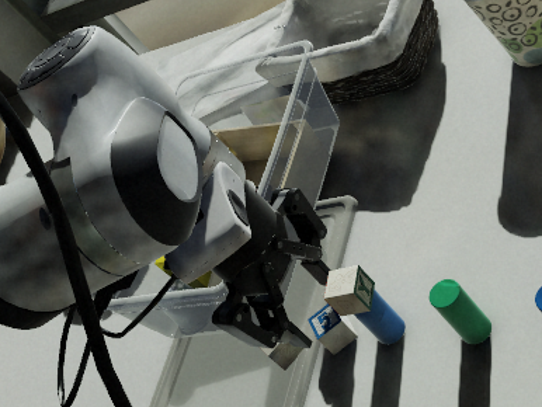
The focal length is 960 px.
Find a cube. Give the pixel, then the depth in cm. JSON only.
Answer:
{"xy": [341, 284], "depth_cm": 83.0}

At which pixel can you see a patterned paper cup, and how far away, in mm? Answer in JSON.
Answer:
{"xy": [499, 0], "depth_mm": 919}

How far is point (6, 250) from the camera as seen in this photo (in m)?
0.646

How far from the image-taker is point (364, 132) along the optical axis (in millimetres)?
1090

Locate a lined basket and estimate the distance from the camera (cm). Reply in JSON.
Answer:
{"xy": [362, 23], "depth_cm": 119.6}

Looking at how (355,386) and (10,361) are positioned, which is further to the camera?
(10,361)

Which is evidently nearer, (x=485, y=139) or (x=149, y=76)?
(x=149, y=76)

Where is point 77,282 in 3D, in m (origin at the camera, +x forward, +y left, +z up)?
(0.350, 0.070, -0.029)

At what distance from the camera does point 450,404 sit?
31.54 inches

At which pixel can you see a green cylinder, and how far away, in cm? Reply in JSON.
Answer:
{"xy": [472, 333], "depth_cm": 81.1}

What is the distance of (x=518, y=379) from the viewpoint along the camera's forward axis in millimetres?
777

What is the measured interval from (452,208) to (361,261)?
4.17 inches

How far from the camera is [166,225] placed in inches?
24.83

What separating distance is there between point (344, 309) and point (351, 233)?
0.571 ft

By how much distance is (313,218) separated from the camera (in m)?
0.870

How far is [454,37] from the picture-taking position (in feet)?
3.607

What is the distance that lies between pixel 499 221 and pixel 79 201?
1.409 ft

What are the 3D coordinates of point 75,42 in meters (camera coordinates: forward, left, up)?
(0.672, 0.135, 0.111)

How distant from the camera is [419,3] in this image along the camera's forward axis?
3.527 ft

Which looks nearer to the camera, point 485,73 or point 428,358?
point 428,358

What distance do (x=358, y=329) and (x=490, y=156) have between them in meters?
0.216
